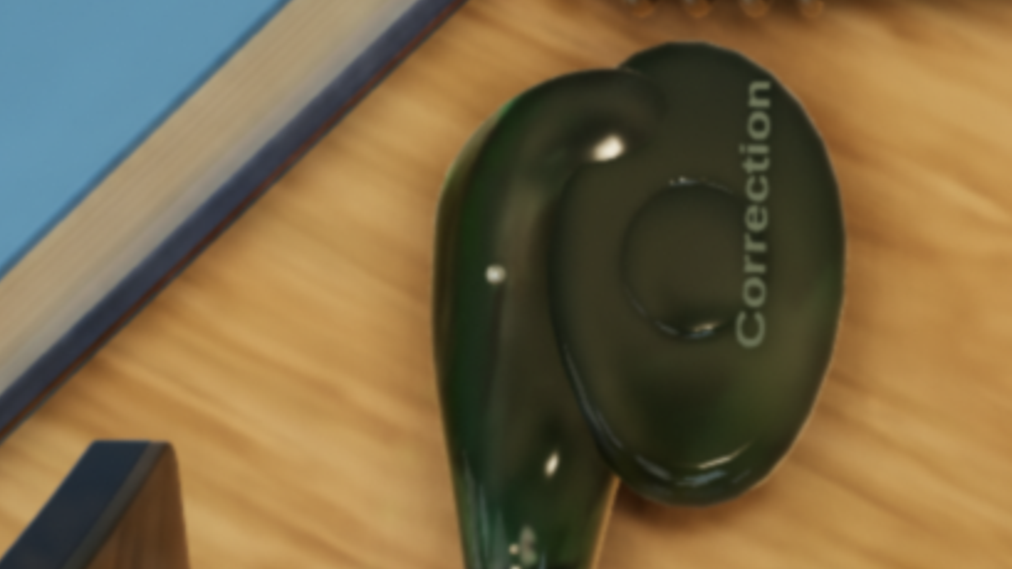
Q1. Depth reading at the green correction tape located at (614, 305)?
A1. The estimated depth of the green correction tape located at (614, 305) from the camera is 0.176 meters.

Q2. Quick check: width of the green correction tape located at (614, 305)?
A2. To grasp the green correction tape located at (614, 305), the gripper must open about 0.051 meters.

